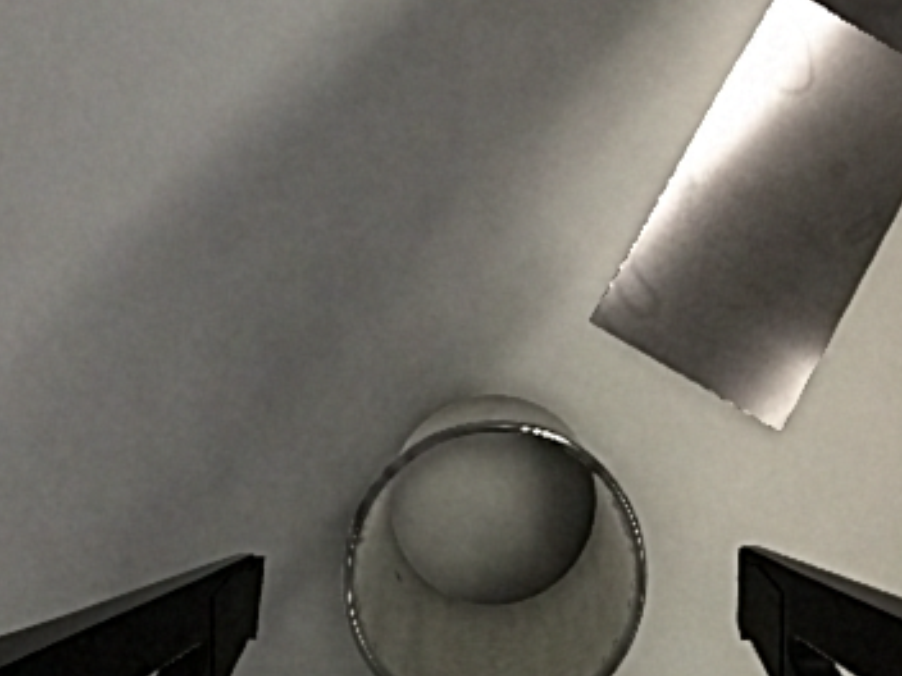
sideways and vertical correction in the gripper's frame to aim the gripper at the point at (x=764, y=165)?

8.7 centimetres to the right and 9.7 centimetres up

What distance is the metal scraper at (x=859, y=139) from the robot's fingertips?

16.8 centimetres

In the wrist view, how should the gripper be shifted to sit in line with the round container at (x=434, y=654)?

1.6 centimetres to the left and 3.6 centimetres down

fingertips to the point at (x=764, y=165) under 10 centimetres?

no

